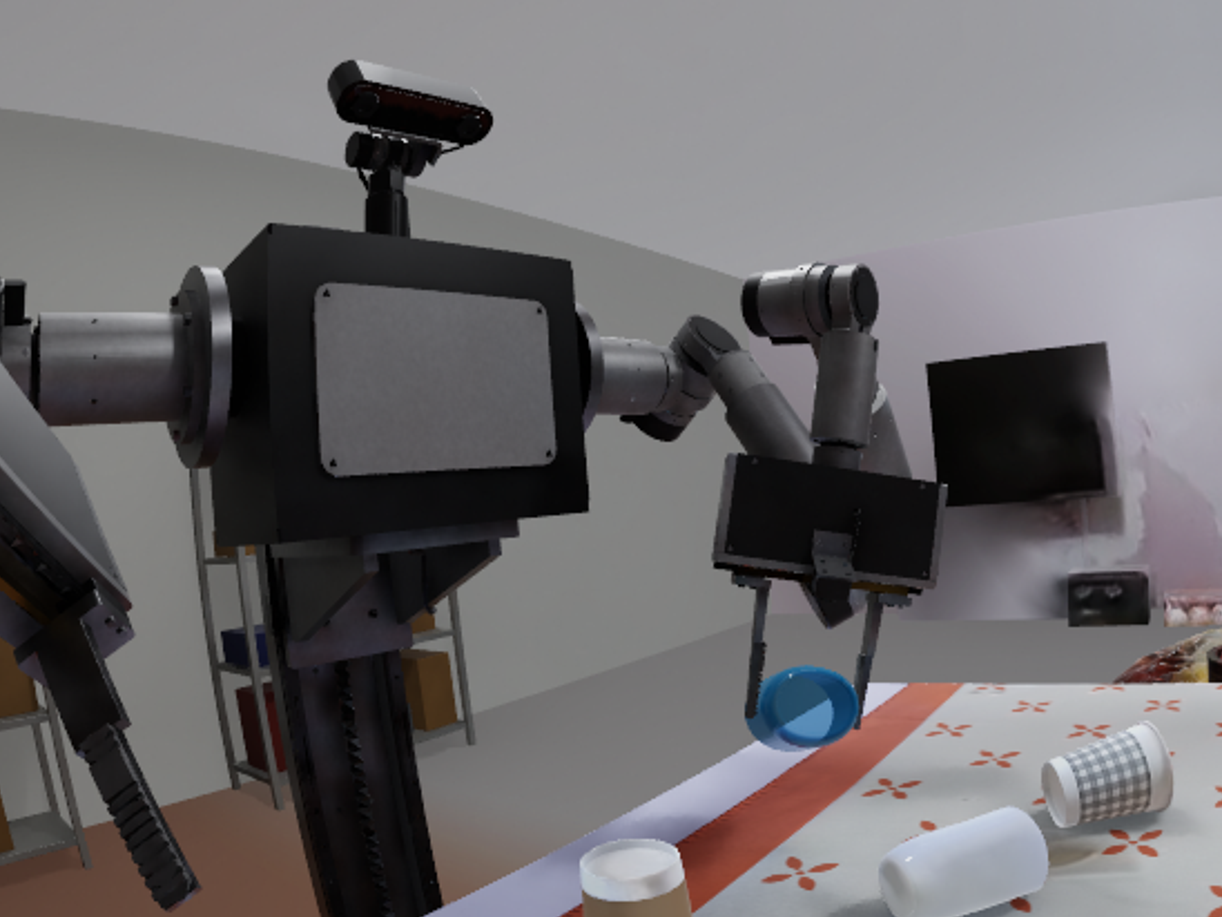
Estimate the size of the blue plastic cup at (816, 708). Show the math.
True size ≈ 6.8 cm
Opposite edges: (758, 708), (857, 708)
Size in the image = 857 − 758 = 99 px
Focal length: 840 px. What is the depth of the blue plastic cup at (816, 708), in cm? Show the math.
Depth = focal length × true size ÷ size in the image = 840 × 6.8 ÷ 99 = 57.7 cm
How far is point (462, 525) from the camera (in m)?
0.654
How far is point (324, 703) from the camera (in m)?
0.814
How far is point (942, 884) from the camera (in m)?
0.447
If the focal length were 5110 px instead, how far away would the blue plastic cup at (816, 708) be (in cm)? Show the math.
Depth = focal length × true size ÷ size in the image = 5110 × 6.8 ÷ 99 = 351.0 cm
